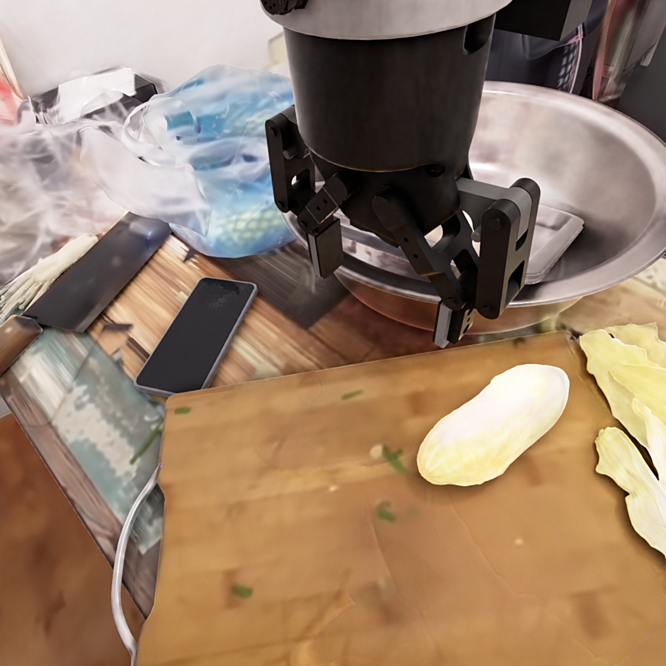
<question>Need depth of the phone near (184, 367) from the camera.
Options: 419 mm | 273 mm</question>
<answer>419 mm</answer>
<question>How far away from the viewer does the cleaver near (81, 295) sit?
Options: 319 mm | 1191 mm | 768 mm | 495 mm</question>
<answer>495 mm</answer>
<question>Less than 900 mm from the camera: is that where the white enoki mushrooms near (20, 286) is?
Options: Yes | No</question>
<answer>Yes</answer>
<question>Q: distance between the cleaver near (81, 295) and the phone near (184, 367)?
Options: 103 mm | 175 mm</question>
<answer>175 mm</answer>
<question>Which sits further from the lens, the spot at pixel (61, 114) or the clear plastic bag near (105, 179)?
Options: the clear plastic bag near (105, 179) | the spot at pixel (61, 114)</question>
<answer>the spot at pixel (61, 114)</answer>
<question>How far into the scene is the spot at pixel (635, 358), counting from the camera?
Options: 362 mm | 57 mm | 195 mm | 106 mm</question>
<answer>362 mm</answer>
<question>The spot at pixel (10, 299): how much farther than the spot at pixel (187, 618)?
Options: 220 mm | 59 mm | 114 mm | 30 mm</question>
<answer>220 mm</answer>
